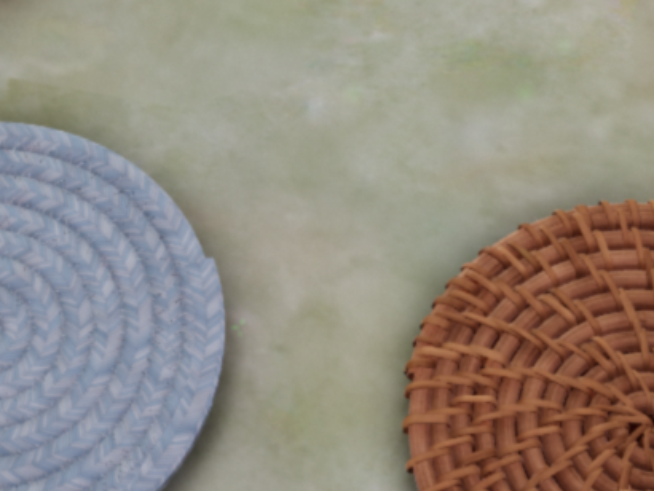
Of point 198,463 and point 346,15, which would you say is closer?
point 198,463

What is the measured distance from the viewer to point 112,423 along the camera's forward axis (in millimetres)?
780

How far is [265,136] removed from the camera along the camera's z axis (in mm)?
819

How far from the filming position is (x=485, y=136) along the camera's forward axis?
822 mm

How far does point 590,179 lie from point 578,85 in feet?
0.079

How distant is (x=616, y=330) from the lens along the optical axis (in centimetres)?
79.6

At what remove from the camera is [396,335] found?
2.621ft

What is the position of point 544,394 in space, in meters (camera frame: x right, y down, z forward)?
(0.047, 0.032, 0.789)

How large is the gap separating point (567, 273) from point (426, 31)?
0.071 metres

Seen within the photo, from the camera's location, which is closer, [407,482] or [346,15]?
[407,482]

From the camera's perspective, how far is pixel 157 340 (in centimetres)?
78.9

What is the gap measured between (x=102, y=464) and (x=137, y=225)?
0.057 meters

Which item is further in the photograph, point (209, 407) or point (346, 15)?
point (346, 15)

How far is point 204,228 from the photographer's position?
80.9 centimetres

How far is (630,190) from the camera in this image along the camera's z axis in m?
0.817

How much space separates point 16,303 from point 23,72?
61 mm

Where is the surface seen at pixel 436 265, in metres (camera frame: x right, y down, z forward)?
(0.024, 0.004, 0.807)

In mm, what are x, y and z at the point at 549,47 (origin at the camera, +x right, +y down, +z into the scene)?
(51, -45, 833)

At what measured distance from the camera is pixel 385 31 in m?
0.833

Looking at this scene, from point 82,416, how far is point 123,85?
0.085 metres

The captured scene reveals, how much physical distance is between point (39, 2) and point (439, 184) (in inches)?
3.99
